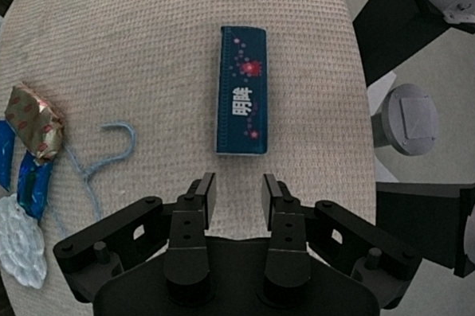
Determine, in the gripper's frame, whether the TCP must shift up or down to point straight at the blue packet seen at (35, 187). down
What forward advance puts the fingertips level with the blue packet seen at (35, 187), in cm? 9
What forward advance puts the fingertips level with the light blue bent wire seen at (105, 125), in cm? 14
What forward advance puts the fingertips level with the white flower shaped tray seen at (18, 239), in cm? 7
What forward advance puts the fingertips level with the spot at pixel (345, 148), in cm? 14
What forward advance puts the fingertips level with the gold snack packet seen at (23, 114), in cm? 11
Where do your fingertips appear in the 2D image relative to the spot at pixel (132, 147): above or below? below
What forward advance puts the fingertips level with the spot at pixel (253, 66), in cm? 13
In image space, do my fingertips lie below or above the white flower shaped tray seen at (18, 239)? above
